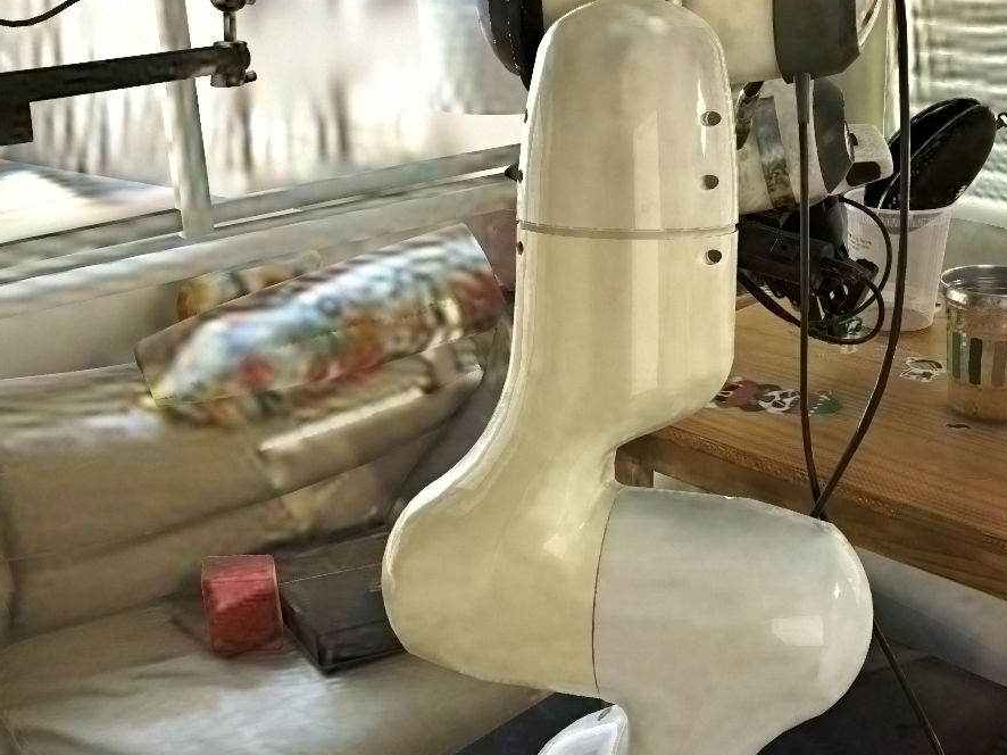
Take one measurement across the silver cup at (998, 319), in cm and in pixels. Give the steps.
Actual size ≈ 14.6 cm
Edge pixels: (998, 264), (998, 420)
Size in pixels = 420 - 264 = 156 px
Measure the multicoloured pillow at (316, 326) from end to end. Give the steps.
Actual size ≈ 65.3 cm
Edge pixels: (145, 380), (493, 271)
Size in pixels = √((493 - 145)² + (380 - 271)²) = 365 px
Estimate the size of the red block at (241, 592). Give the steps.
Actual size ≈ 13.8 cm
Edge pixels: (240, 556), (243, 651)
Size in pixels = √((243 - 240)² + (651 - 556)²) = 95 px
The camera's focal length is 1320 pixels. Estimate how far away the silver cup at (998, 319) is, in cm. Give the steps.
Distance from the camera = focal length × actual size / size in pixels = 1320 × 14.6 / 156 = 123.5 cm
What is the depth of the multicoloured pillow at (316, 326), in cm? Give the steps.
Distance from the camera = focal length × actual size / size in pixels = 1320 × 65.3 / 365 = 236.2 cm
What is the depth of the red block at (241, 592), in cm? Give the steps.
Distance from the camera = focal length × actual size / size in pixels = 1320 × 13.8 / 95 = 191.7 cm
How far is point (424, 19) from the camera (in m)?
2.53
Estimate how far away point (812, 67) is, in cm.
67.4
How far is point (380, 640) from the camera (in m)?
1.90
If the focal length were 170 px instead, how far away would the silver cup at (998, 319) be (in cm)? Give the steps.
Distance from the camera = focal length × actual size / size in pixels = 170 × 14.6 / 156 = 15.9 cm
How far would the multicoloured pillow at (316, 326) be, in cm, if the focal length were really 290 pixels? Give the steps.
Distance from the camera = focal length × actual size / size in pixels = 290 × 65.3 / 365 = 51.9 cm
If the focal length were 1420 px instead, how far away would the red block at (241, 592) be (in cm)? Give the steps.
Distance from the camera = focal length × actual size / size in pixels = 1420 × 13.8 / 95 = 206.3 cm
